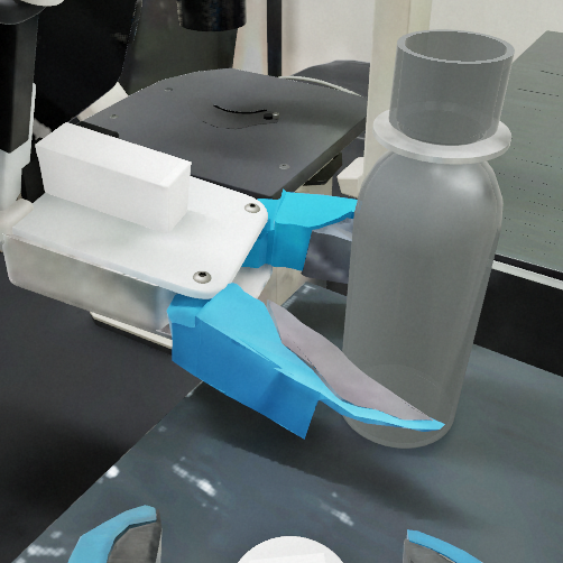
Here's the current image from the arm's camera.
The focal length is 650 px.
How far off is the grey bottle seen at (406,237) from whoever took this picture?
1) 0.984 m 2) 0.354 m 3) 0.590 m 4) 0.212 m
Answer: 4
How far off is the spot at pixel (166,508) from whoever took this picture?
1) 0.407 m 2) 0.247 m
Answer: 2
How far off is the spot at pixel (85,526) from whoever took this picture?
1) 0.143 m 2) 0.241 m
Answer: 2
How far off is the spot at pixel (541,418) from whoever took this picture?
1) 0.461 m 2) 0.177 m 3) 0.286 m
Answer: 3
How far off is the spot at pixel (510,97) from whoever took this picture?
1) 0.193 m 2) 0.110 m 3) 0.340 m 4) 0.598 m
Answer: 4
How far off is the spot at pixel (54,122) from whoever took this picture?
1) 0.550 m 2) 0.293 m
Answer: 2
